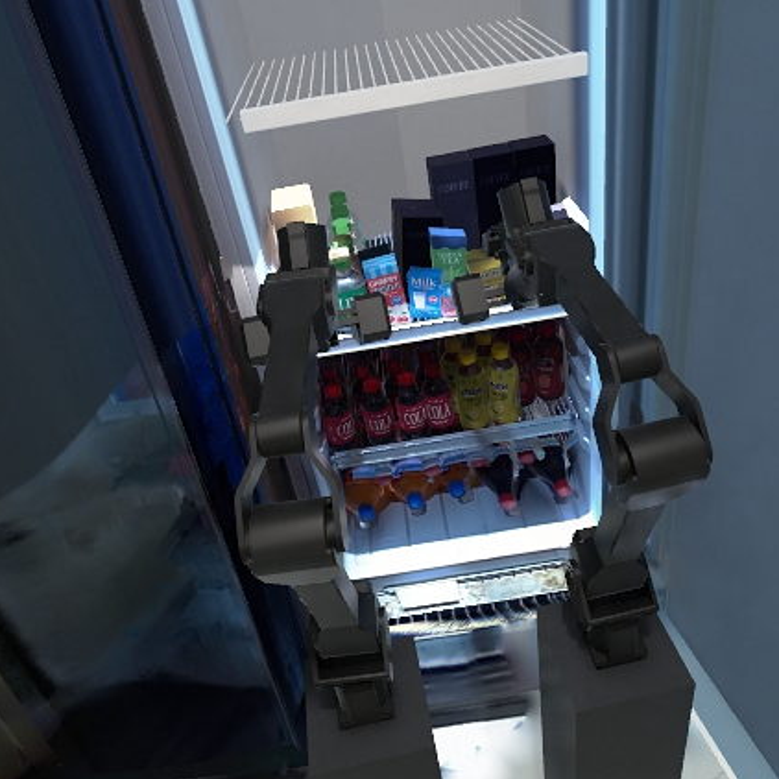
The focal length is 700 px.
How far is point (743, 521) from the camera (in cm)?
82.1
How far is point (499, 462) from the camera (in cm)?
133.5
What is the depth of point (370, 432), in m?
1.195
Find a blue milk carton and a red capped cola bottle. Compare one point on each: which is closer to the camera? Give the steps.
Blue milk carton: at (425, 303), depth ~ 104.0 cm
Red capped cola bottle: at (414, 414), depth ~ 117.2 cm
Compare the depths: 104.0 < 117.2
Answer: blue milk carton
